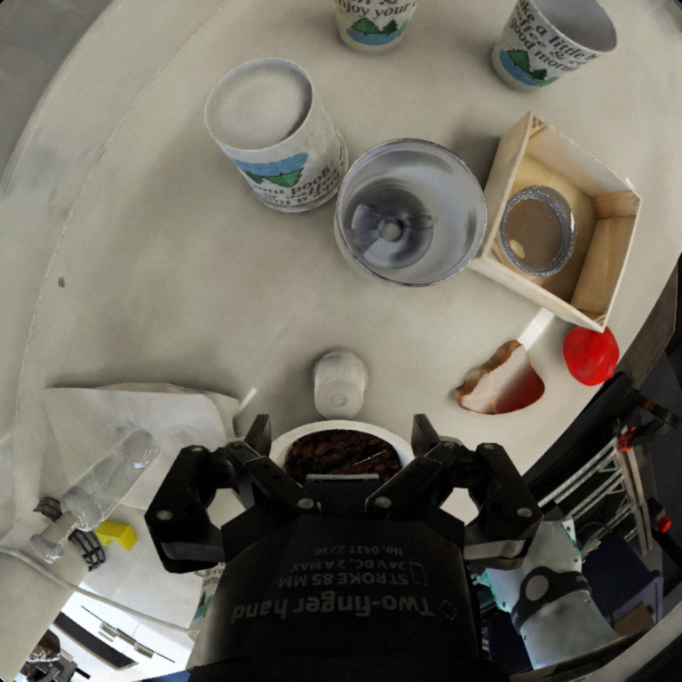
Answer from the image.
How far is the white bowl @ [401, 447] located from the point at [258, 153]?
22.7 cm.
The black tumbler @ [383, 206] — depth?
25.4 cm.
Is the gap between the camera and the toy steak @ [495, 395] smaller than 20 cm? Write 1 for yes and 0 for no.
0
What is the distance between the camera and the white bowl @ [401, 447]?
25.0 cm.
How much farther into the scene does the small whitish container @ [337, 376] lie than the point at [258, 153]?
10.3 cm.
